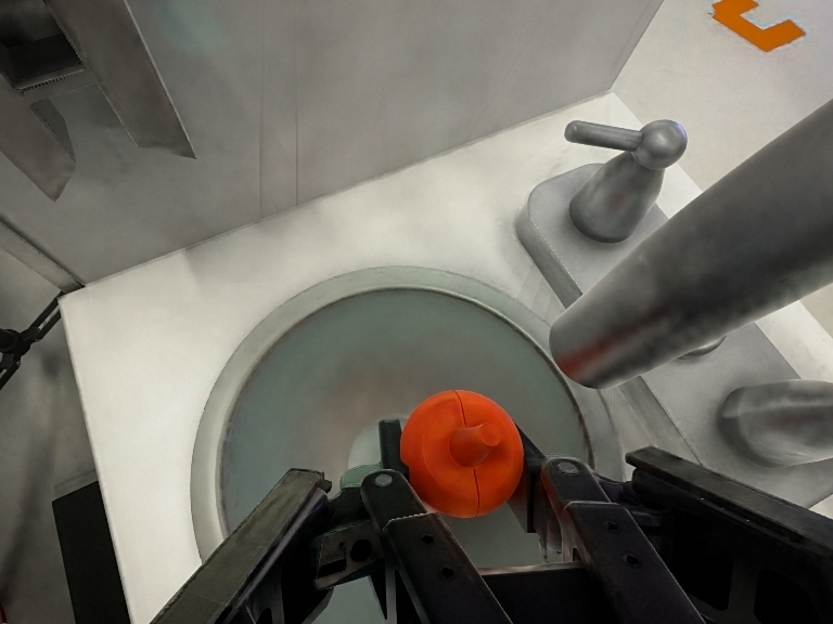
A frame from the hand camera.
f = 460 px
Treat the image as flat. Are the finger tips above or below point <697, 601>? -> In the image, the finger tips are above point <697, 601>.
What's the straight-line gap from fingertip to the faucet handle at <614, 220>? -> About 0.113 m from the faucet handle at <614, 220>.
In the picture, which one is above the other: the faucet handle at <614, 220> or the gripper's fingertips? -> In the picture, the faucet handle at <614, 220> is above the gripper's fingertips.
